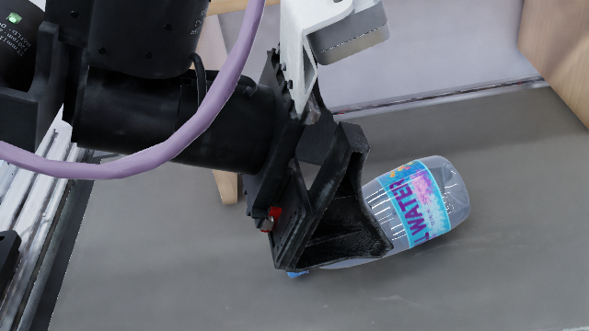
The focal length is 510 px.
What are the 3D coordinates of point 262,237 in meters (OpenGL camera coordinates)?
(-0.030, -0.068, -0.485)

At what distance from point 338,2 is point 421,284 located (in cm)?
26.1

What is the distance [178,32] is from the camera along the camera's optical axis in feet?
0.793

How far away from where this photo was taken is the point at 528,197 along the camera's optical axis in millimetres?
478

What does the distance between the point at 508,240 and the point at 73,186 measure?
18.77 inches

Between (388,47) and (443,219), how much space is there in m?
0.315

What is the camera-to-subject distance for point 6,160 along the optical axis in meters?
0.198

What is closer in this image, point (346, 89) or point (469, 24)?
point (469, 24)

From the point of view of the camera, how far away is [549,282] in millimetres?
408

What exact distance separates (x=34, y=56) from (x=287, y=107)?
0.136 meters

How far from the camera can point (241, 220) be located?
1.660 feet

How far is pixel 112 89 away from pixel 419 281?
0.945 ft

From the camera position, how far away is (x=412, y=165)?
42.4cm

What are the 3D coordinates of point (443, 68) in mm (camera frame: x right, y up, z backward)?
(198, 129, -684)

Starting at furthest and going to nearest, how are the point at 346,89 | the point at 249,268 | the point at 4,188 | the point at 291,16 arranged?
the point at 346,89, the point at 4,188, the point at 249,268, the point at 291,16

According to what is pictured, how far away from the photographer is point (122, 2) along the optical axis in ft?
0.741

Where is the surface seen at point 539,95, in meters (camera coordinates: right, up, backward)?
(0.282, 0.081, -0.590)

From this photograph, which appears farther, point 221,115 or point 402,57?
point 402,57

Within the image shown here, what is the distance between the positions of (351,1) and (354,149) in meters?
0.072

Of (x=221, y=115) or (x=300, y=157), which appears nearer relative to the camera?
(x=221, y=115)

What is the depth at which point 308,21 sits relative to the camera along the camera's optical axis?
249mm

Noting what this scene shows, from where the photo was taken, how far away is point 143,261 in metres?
0.483

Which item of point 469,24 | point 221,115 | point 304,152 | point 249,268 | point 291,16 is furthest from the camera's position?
point 469,24
